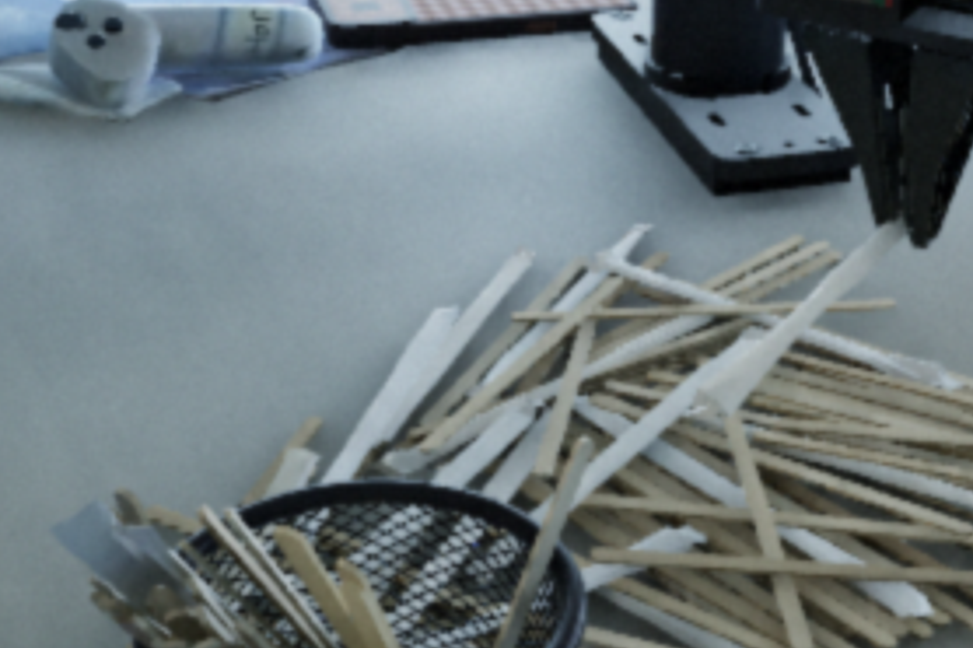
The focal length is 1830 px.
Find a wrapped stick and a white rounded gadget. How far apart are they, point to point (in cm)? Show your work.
Wrapped stick: at (771, 345), depth ≈ 49.6 cm
White rounded gadget: at (110, 47), depth ≈ 85.5 cm
Difference across the image ≈ 30.6 cm
Depth difference = 85.5 - 49.6 = 35.9 cm
Straight-line distance = sqrt(difference across the image^2 + depth difference^2) = sqrt(30.6^2 + 35.9^2) = 47.2 cm
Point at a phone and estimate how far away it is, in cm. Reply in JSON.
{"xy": [460, 15], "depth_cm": 94.9}
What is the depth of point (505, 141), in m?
0.835
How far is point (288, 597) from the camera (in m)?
0.346
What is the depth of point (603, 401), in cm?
60.7
